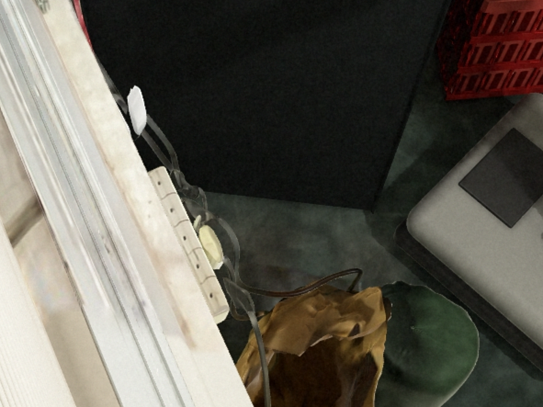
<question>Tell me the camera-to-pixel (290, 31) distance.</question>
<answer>Roughly 1.68 m</answer>
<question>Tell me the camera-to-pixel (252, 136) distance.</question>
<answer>Roughly 2.05 m</answer>
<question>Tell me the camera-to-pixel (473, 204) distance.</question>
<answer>Roughly 2.15 m</answer>
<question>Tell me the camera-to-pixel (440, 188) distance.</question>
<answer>Roughly 2.17 m</answer>
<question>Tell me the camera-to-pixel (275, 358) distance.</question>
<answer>Roughly 1.76 m</answer>
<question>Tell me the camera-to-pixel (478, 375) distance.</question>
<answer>Roughly 2.22 m</answer>
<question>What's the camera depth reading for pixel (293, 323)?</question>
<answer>Roughly 1.57 m</answer>
